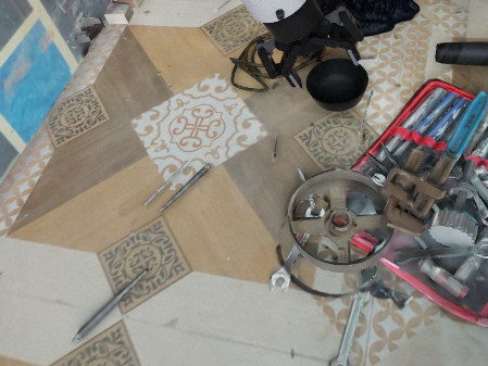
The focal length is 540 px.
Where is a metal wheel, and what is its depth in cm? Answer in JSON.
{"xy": [348, 224], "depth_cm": 74.4}
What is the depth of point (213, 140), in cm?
91.1
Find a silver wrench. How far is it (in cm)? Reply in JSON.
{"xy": [359, 304], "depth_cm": 69.1}
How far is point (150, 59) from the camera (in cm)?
107.1
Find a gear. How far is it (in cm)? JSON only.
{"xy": [445, 231], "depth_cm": 69.1}
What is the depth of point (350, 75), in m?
0.924
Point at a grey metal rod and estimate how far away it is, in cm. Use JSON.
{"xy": [195, 177], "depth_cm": 85.9}
